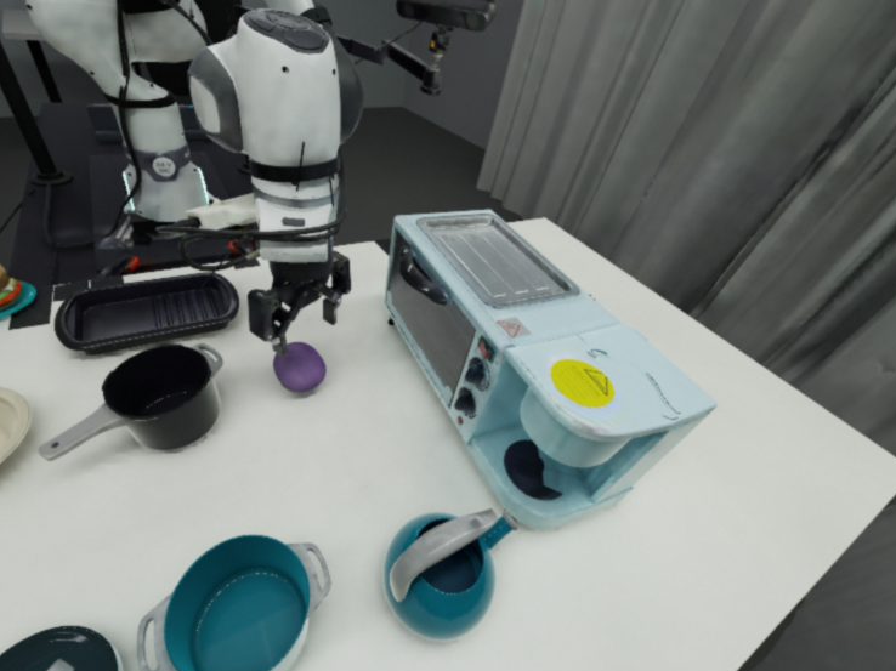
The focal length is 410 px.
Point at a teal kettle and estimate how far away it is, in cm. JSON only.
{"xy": [446, 563], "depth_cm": 46.2}
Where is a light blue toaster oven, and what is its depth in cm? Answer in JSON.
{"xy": [505, 387], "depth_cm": 48.3}
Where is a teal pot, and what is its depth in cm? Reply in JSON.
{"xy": [209, 625], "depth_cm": 39.2}
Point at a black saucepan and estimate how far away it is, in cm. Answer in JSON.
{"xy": [180, 385], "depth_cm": 57.5}
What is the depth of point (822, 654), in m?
0.937
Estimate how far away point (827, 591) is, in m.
1.212
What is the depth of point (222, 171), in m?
1.227
